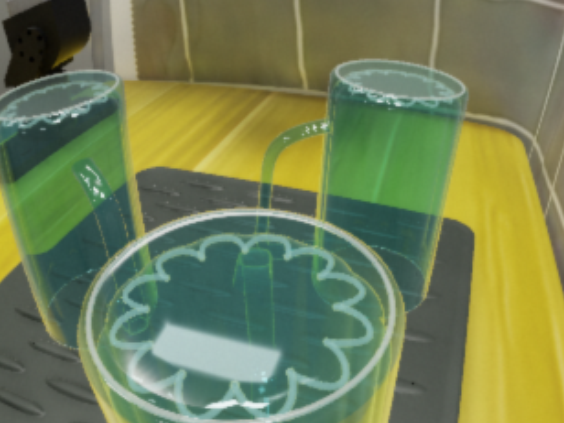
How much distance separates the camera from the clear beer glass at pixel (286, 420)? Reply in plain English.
It's roughly 78 mm from the lens.
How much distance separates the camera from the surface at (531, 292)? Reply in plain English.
It's roughly 316 mm from the lens.
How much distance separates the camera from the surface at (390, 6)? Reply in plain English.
It's roughly 534 mm from the lens.
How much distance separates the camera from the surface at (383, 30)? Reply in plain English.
It's roughly 556 mm from the lens.
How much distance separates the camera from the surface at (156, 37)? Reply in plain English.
It's roughly 661 mm from the lens.
